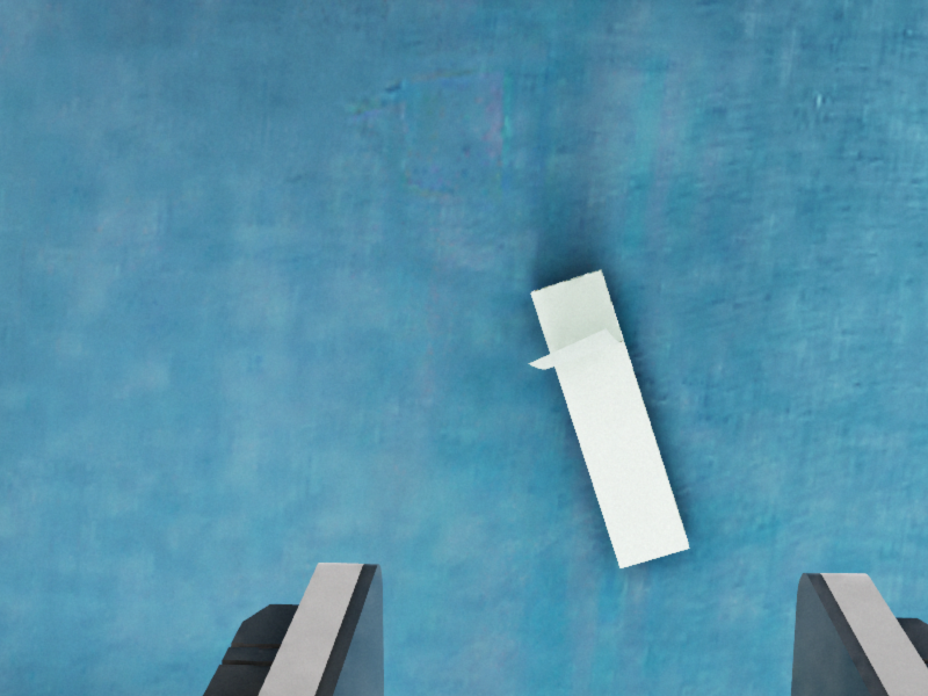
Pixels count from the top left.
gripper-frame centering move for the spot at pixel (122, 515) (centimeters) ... left 12.1, down 6.4
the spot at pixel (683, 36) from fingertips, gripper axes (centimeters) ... right 3.1, up 6.6, forward 23.2
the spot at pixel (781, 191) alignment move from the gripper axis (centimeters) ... right 5.7, up 2.7
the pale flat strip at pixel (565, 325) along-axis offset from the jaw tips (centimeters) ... 21.4
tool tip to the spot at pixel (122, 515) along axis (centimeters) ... 22.5
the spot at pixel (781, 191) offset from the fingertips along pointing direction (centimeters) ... 22.6
